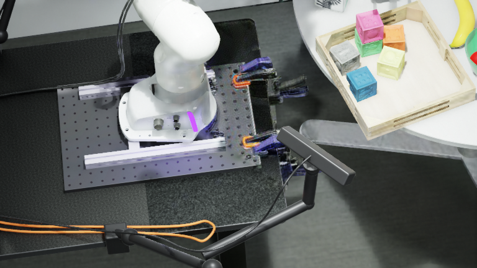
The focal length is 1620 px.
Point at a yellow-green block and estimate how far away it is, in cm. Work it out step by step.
Pixel: (388, 59)
Opposite edges: (386, 77), (394, 48)
Size in pixels = √((394 − 386)² + (77 − 48)²) = 30 px
Actual size ≈ 7.2 cm
Depth = focal length × actual size ÷ size in pixels = 1620 × 7.2 ÷ 30 = 388.8 cm
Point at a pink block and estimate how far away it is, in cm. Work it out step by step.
Pixel: (375, 26)
Opposite edges: (366, 11), (373, 41)
Size in pixels = √((373 − 366)² + (41 − 11)²) = 31 px
Actual size ≈ 7.3 cm
Depth = focal length × actual size ÷ size in pixels = 1620 × 7.3 ÷ 31 = 381.5 cm
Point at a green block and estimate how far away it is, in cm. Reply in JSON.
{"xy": [378, 46], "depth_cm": 391.1}
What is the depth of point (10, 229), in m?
3.65
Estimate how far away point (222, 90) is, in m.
3.84
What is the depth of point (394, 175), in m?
4.60
